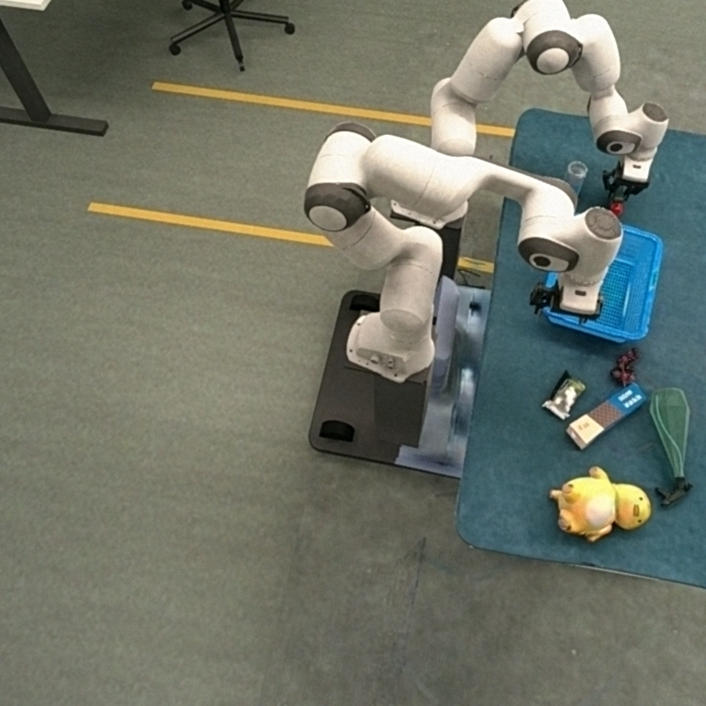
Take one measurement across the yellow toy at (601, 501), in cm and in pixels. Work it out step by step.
Physical size: about 19.2 cm
Edge pixels: (560, 515), (640, 489)
Size in pixels = sqrt((640 - 560)^2 + (515 - 489)^2) = 84 px
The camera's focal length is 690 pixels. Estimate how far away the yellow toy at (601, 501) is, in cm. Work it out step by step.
Distance from the camera = focal length * physical size / size in pixels = 690 * 19.2 / 84 = 157.7 cm
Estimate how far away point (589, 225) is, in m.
1.20
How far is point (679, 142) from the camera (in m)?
2.20
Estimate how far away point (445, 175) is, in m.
1.17
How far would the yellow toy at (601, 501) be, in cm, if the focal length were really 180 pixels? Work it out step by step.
Distance from the camera = focal length * physical size / size in pixels = 180 * 19.2 / 84 = 41.1 cm
